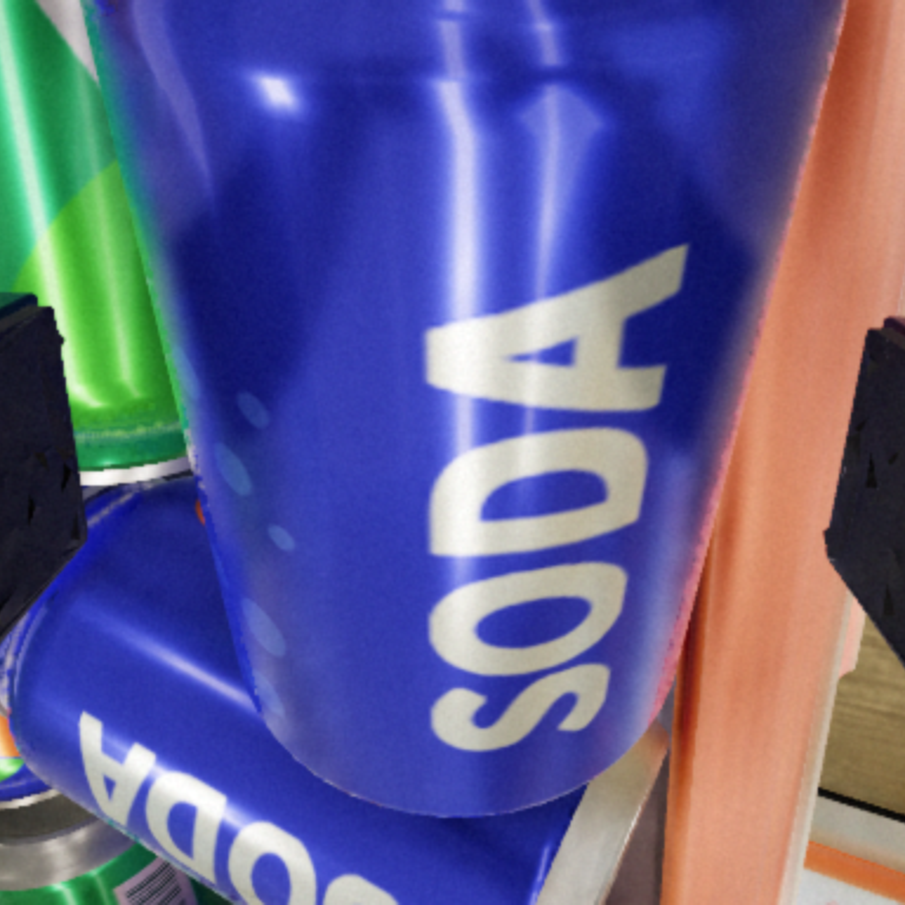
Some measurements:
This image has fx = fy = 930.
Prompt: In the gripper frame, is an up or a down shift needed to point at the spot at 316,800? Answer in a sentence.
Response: To aim directly at the spot at 316,800, the end effector must shift, in its own frame, down.

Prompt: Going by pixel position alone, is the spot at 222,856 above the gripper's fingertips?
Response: No.

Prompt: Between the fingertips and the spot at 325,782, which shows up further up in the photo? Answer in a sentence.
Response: The fingertips are further up in the photo.

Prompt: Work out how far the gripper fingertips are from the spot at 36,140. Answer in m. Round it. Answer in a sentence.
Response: The straight-line distance between the gripper tips and the spot at 36,140 is 0.06m.

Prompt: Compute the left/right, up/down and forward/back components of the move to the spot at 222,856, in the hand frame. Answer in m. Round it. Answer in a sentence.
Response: My fingers reach the spot at 222,856 once I move 0.04m to the left, 0.08m down and 0.02m forward.

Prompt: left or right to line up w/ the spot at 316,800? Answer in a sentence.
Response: Relative to my fingers, the spot at 316,800 is on my left.

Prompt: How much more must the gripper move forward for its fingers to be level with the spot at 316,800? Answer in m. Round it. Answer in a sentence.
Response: Along where the gripper points, the separation between its tips and the spot at 316,800 is 0.02m.

